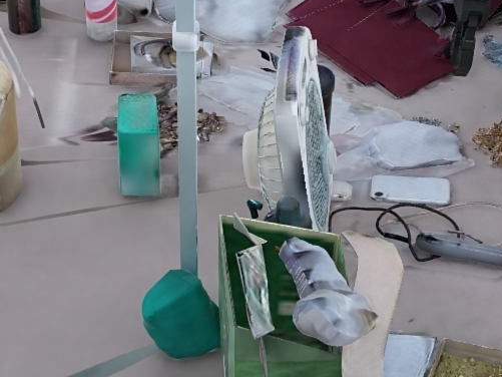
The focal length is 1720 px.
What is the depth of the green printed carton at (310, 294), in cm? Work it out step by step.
True span ≈ 28.7 cm
Opposite edges: (218, 294), (399, 294)
Span in pixels = 399 - 218 = 181 px
Distance = focal length * true span / span in pixels = 1720 * 28.7 / 181 = 272.7 cm
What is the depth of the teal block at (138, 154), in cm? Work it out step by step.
True span ≈ 18.8 cm
Opposite edges: (137, 93), (140, 196)
Span in pixels = sqrt((140 - 137)^2 + (196 - 93)^2) = 103 px
Distance = focal length * true span / span in pixels = 1720 * 18.8 / 103 = 313.9 cm
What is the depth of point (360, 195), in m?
3.17
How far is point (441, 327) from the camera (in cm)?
288.6
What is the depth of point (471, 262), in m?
3.03
